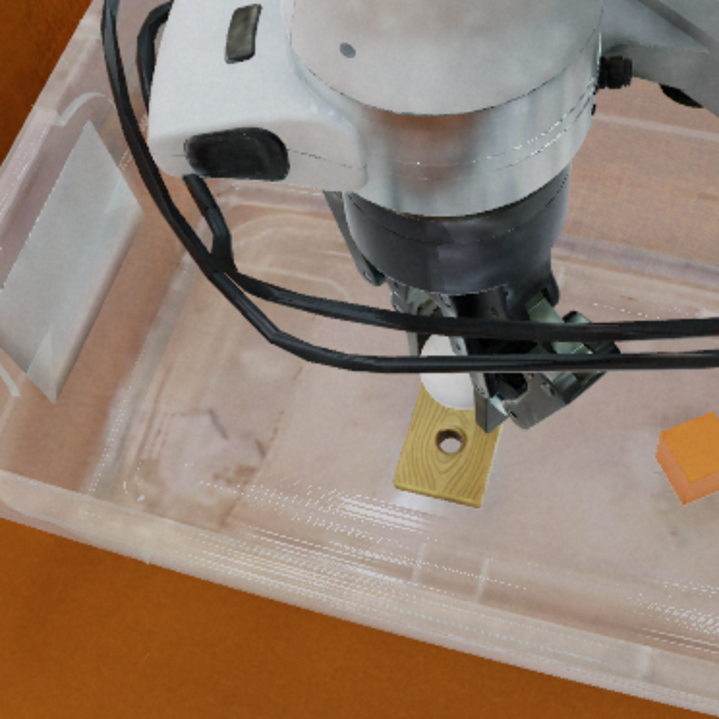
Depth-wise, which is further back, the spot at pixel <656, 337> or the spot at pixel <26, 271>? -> the spot at pixel <26, 271>
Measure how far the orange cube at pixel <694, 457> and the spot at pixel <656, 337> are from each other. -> 224 millimetres
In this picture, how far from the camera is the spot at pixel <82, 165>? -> 571 millimetres
